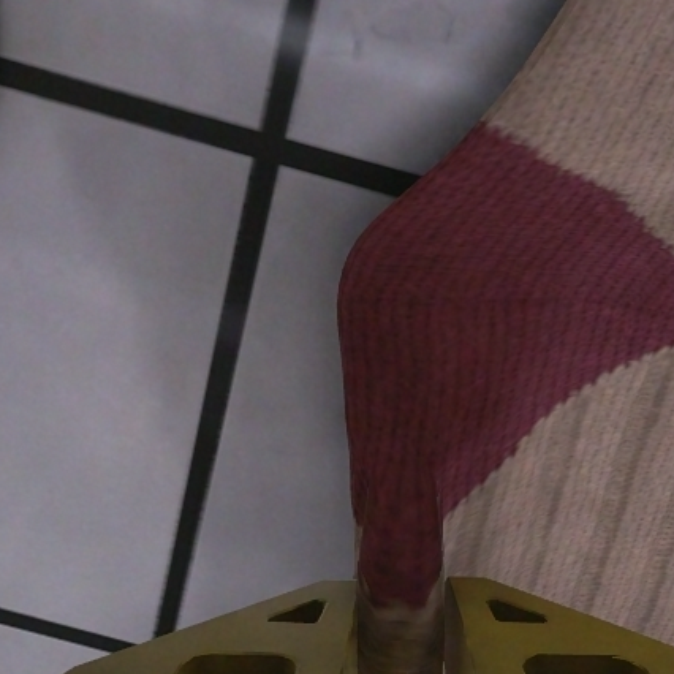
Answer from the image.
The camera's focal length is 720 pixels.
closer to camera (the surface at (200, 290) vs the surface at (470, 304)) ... The surface at (470, 304).
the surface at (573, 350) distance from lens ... 3.7 inches.
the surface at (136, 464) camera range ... 4.9 inches.
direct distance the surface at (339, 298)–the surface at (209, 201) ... 1.2 inches.
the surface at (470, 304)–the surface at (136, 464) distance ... 2.7 inches.
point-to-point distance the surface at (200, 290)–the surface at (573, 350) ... 2.2 inches.
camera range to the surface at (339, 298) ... 3.5 inches.
